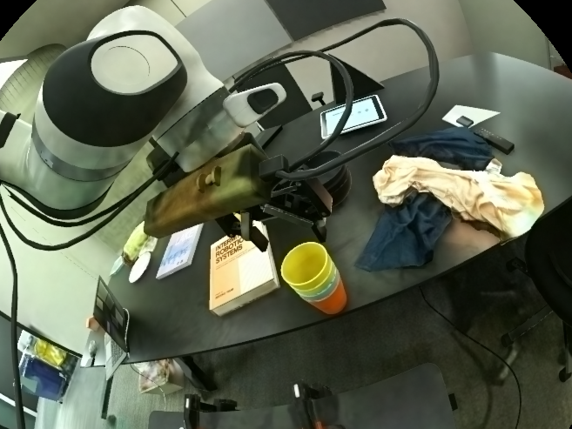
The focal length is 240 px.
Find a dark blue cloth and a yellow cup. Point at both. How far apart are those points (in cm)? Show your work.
Dark blue cloth: at (409, 238), depth ≈ 41.9 cm
Yellow cup: at (314, 259), depth ≈ 40.3 cm
Gap across the image ≈ 20.2 cm
Depth gap = 41.9 − 40.3 = 1.6 cm
Distance = √(gap across the image² + depth gap²) = √(20.2² + 1.6²) = 20.3 cm
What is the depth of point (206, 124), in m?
0.177
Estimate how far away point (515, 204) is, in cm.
30.9
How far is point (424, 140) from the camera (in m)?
0.439
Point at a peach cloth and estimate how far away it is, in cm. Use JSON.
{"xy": [481, 205], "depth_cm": 33.2}
